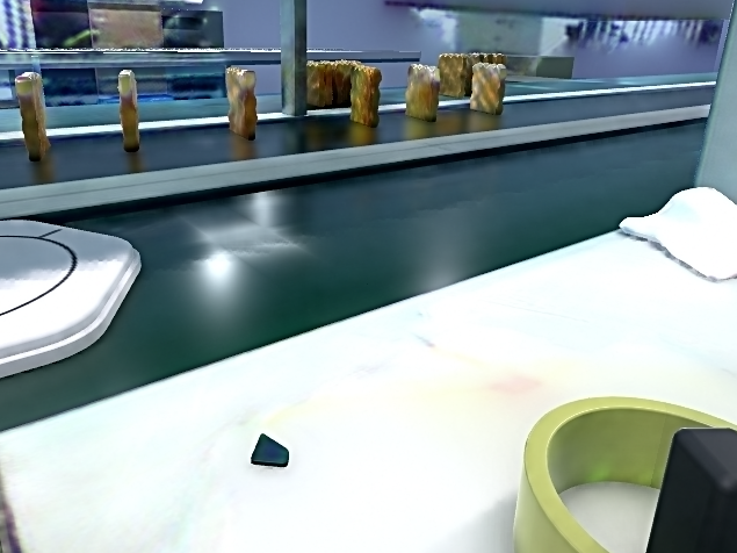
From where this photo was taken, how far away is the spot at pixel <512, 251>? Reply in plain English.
483 mm or so.
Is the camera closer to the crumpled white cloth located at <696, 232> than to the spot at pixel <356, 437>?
No
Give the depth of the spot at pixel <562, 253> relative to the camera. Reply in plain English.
The spot at pixel <562, 253> sits about 440 mm away.
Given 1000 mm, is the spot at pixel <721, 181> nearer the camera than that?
Yes
